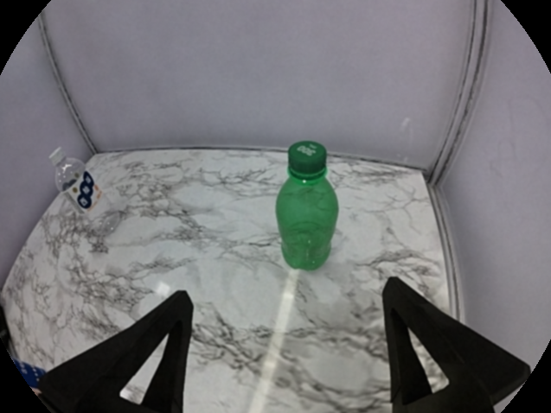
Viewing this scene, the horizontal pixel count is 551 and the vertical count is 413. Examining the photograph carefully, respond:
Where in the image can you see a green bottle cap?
[314, 159]

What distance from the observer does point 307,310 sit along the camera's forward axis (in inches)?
8.79

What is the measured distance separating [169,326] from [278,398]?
7.17 inches

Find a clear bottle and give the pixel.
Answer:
(93,202)

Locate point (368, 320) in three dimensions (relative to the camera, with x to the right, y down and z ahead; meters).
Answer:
(0.109, 0.133, 0.204)

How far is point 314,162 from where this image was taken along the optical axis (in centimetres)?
14.4

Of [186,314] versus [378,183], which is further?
[378,183]

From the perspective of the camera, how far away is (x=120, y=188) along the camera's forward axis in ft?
1.411

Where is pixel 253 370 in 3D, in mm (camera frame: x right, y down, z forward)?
(-24, 179, 180)

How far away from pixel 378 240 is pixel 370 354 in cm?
15.7

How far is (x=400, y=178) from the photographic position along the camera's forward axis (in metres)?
0.353

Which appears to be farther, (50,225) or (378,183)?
(50,225)

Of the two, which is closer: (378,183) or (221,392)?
(221,392)

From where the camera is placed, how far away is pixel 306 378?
6.65 inches

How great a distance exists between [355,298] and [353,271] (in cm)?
3.7

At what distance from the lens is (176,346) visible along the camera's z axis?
0.073 meters

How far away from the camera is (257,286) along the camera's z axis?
0.821 ft

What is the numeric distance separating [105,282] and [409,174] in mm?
599

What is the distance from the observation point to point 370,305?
0.215 meters
